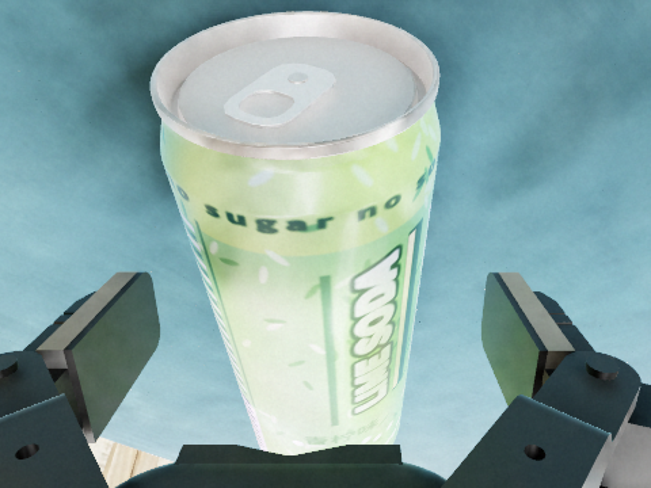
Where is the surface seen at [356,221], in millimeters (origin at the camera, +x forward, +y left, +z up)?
(86, -5, 4)

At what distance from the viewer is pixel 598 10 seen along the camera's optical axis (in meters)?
0.110

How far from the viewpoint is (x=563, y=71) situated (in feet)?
0.396

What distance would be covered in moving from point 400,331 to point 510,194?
0.194ft

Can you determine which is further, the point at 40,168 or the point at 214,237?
the point at 40,168

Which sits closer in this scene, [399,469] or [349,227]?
[399,469]

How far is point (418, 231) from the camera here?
0.102 metres

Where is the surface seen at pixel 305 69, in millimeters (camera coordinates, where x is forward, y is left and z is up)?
(98, 4, 34)

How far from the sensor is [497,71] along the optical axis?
121 mm

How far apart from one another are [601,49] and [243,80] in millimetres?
86

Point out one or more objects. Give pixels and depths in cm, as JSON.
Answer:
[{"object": "green can", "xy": [315, 239], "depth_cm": 8.6}]

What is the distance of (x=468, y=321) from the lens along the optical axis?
0.645 ft

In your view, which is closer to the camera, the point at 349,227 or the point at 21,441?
the point at 21,441

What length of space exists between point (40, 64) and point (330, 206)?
0.091m

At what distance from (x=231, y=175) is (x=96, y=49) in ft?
0.220

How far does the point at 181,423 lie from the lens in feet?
0.879

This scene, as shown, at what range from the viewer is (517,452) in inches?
2.32

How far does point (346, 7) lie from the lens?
11.2 cm
